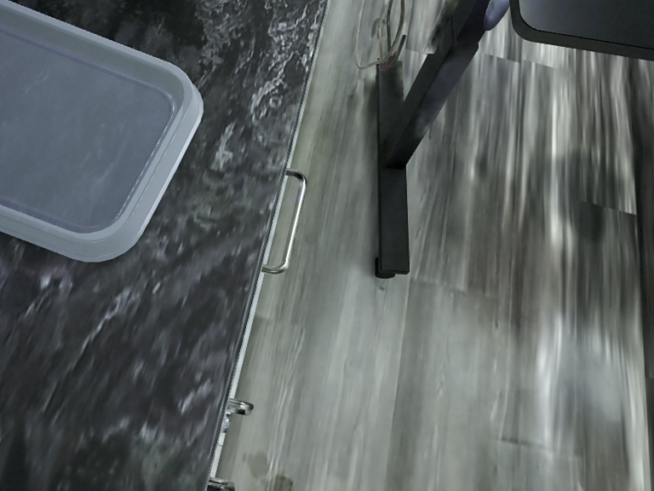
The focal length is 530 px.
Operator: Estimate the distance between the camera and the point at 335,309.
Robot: 124.2 centimetres
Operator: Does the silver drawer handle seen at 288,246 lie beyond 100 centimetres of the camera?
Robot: no
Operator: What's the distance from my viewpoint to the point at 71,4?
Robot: 38.4 centimetres
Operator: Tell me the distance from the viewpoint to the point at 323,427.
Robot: 114.1 centimetres
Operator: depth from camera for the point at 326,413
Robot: 115.3 centimetres
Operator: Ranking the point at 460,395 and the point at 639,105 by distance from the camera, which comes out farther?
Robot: the point at 639,105
